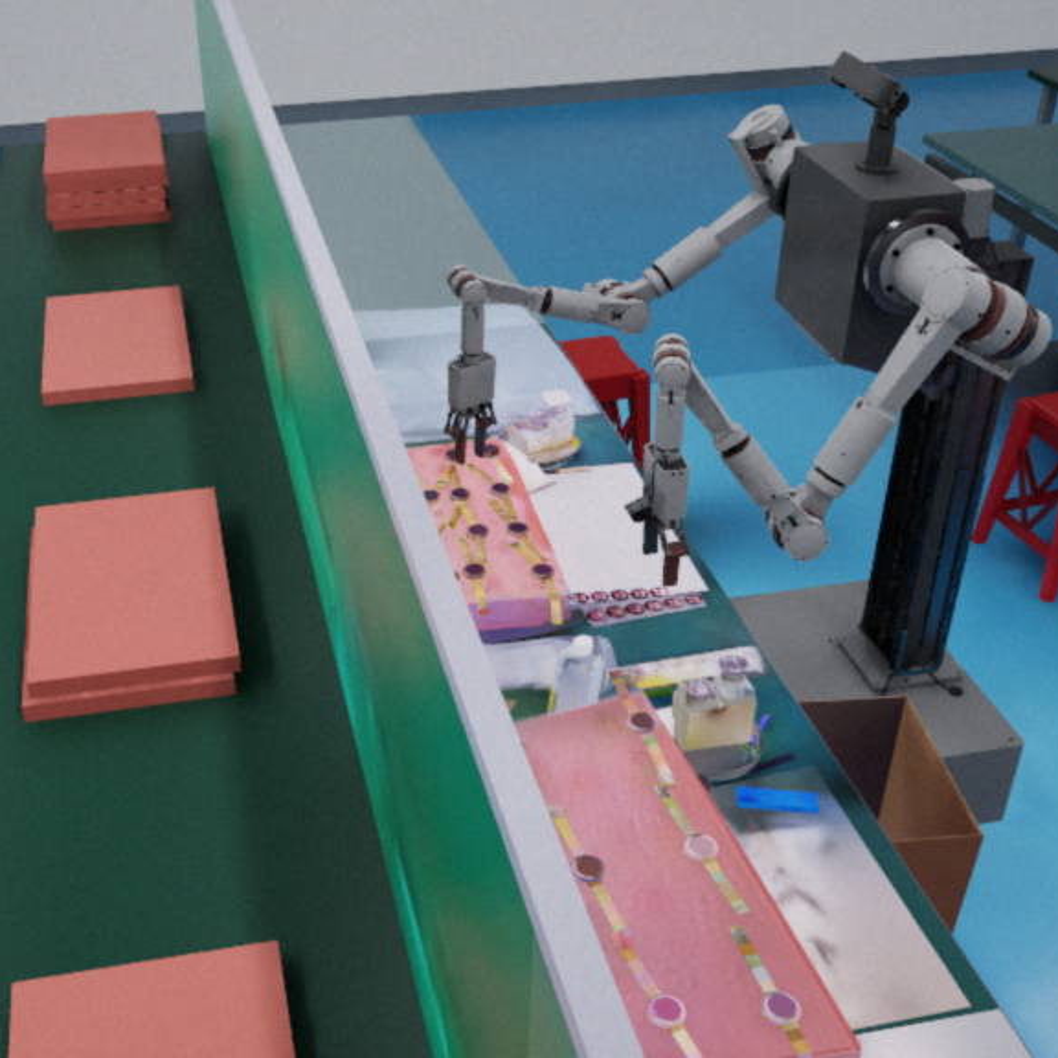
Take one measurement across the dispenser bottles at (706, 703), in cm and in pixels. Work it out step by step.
Actual size ≈ 12.0 cm
Edges: (672, 708), (756, 696)
Apparent size = √((756 − 672)² + (708 − 696)²) = 85 px
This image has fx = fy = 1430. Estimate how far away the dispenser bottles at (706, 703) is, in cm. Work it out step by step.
Depth = focal length × actual size / apparent size = 1430 × 12.0 / 85 = 201.9 cm
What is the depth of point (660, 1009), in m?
1.532
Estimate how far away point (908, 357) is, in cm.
200.4
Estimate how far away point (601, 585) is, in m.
2.444
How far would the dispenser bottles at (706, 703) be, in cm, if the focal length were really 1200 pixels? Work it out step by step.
Depth = focal length × actual size / apparent size = 1200 × 12.0 / 85 = 169.4 cm
